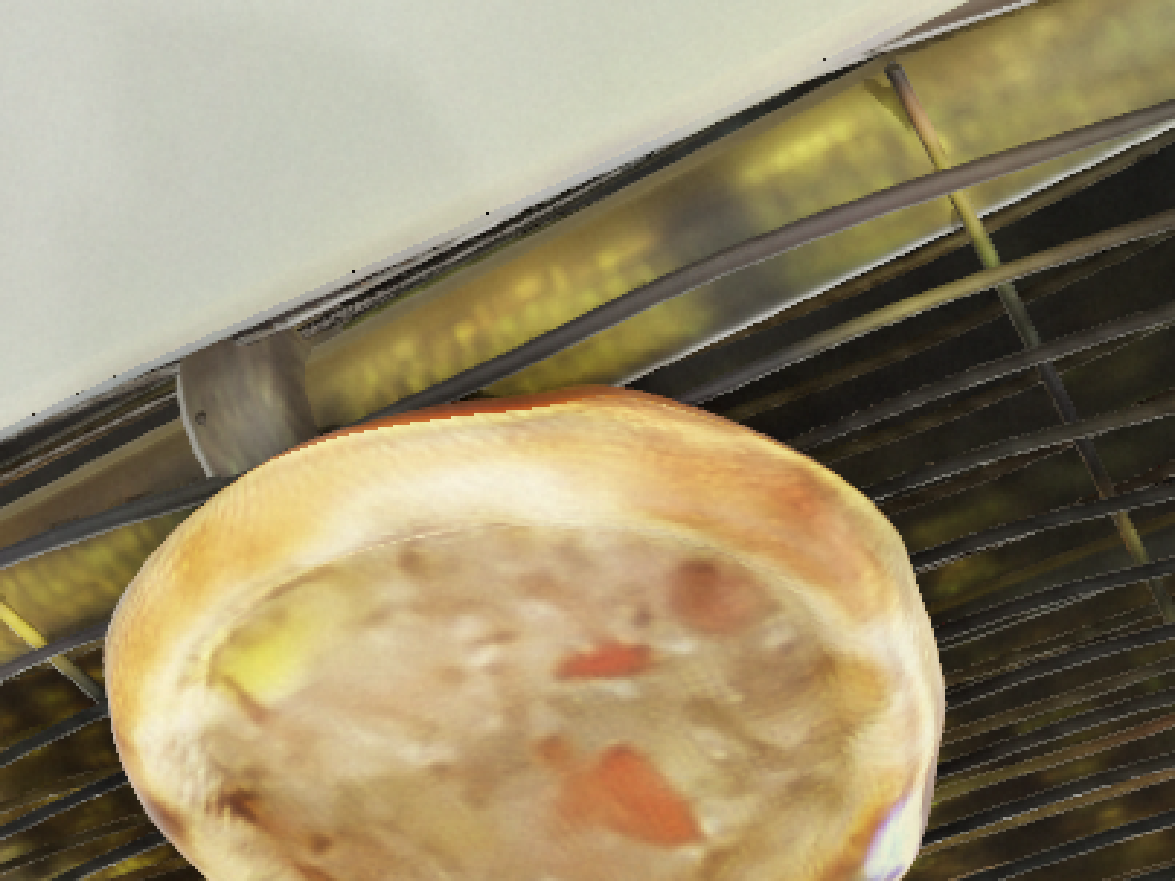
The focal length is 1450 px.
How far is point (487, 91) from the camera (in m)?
0.13
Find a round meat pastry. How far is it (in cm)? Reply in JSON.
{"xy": [606, 742], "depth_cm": 18.2}
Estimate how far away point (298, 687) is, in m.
0.17
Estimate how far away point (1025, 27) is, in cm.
14.7
